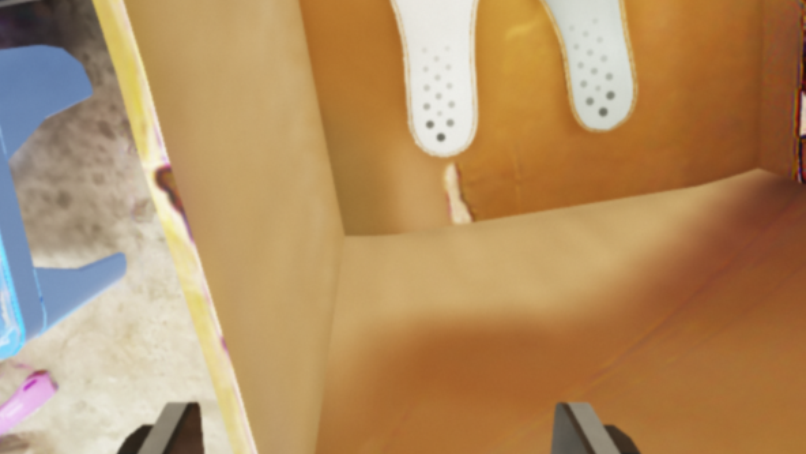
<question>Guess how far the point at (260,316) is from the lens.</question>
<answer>Around 9.7 inches.</answer>
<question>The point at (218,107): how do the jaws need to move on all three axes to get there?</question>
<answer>2.4 inches to the left; 2.7 inches up; 4.3 inches forward.</answer>
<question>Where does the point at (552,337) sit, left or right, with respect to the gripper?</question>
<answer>Right.</answer>
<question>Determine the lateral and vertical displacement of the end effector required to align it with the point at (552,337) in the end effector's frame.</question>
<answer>4.5 inches to the right; 3.4 inches down.</answer>
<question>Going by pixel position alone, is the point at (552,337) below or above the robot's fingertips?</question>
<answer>Above.</answer>
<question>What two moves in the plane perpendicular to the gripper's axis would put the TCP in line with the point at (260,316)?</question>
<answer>1.8 inches to the left; 0.5 inches down.</answer>
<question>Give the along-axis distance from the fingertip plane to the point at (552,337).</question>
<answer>Around 8.7 inches.</answer>
